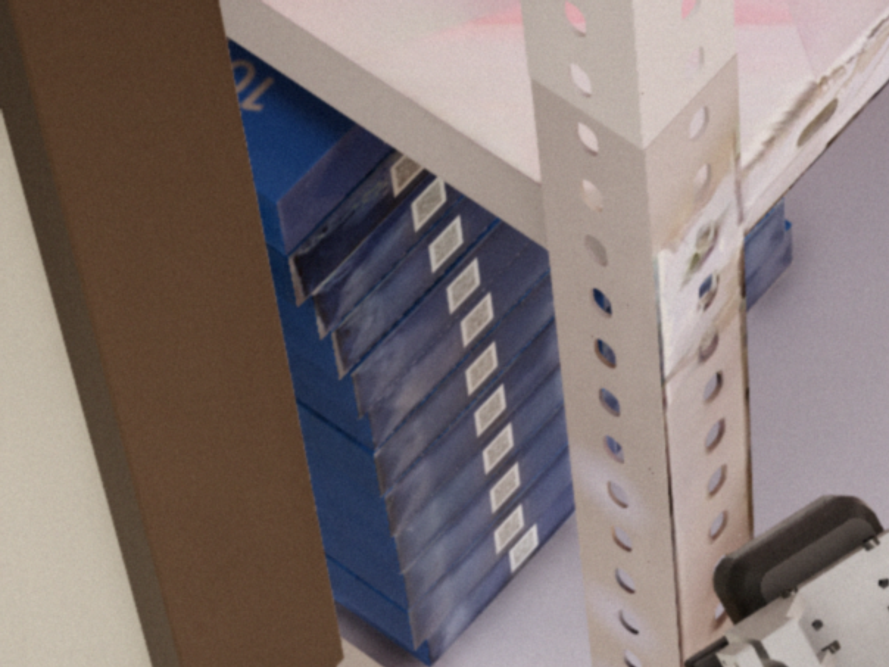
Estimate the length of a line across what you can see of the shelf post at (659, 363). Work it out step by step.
True span: about 5.1 cm
Opposite edges: (561, 374), (747, 355)
Span in the image = sqrt((747 - 561)^2 + (374 - 355)^2) = 187 px
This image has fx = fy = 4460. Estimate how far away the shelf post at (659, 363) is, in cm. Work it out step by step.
Depth = focal length * true span / span in the image = 4460 * 5.1 / 187 = 121.6 cm
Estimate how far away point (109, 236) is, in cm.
79.8
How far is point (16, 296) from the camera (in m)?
0.81
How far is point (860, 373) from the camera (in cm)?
155.3
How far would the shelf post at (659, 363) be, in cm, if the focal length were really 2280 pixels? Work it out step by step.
Depth = focal length * true span / span in the image = 2280 * 5.1 / 187 = 62.2 cm
